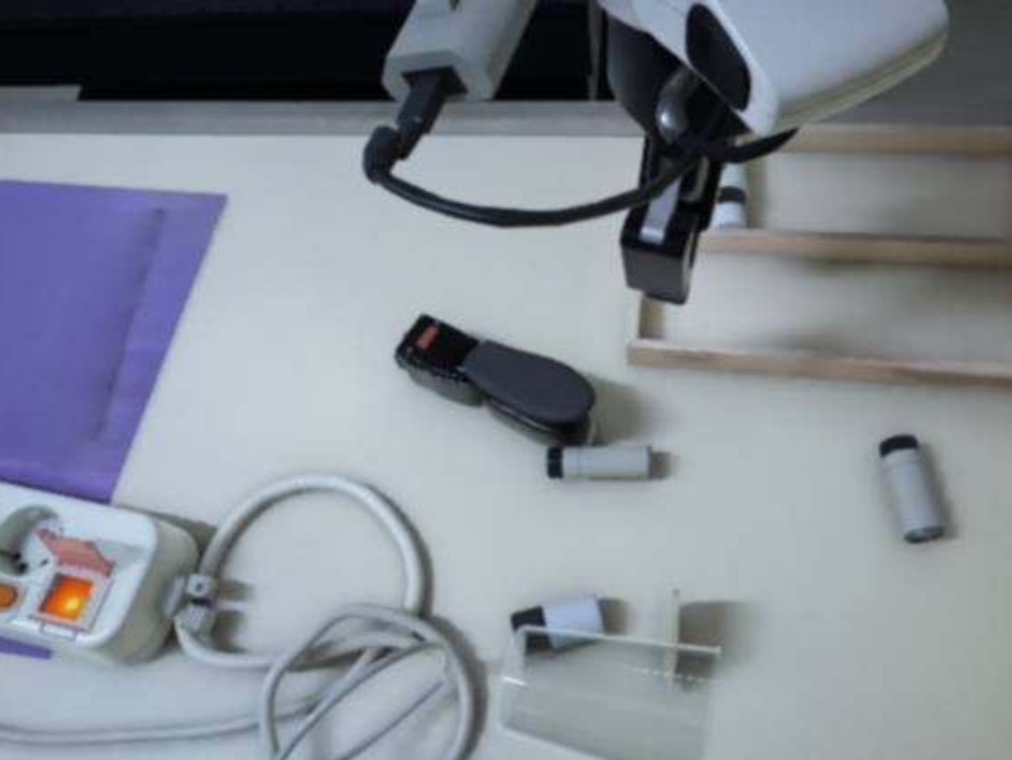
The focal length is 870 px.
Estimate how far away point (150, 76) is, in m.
0.745
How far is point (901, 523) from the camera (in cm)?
46.9
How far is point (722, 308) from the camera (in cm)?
54.8
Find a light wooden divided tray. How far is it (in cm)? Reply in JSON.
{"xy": [1011, 236], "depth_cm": 55.5}
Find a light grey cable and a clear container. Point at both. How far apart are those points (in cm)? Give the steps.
Light grey cable: at (222, 724), depth ≈ 45.4 cm
Clear container: at (656, 732), depth ≈ 38.3 cm
Offset in the image plane ≈ 22.0 cm
Depth offset = 45.4 - 38.3 = 7.1 cm
Straight-line distance = √(offset in the image plane² + depth offset²) = √(22.0² + 7.1²) = 23.1 cm
